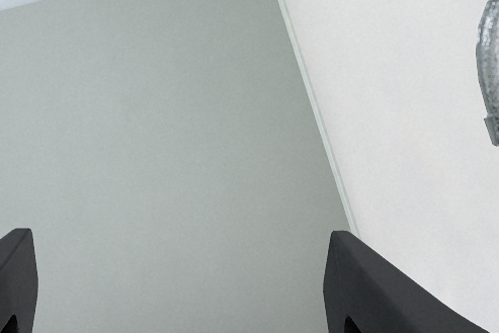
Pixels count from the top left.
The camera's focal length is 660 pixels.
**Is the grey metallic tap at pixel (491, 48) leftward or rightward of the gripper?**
Right.

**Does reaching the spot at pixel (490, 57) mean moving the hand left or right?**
Right.

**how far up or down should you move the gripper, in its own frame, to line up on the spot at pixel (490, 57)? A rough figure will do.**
Down 0.09 m.

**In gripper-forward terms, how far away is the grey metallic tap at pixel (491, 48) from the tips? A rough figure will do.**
Approximately 0.27 m.

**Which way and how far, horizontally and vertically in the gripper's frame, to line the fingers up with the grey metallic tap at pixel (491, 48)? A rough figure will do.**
Right 0.19 m, down 0.08 m.

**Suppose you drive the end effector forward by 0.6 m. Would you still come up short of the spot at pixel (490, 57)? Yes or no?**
No.

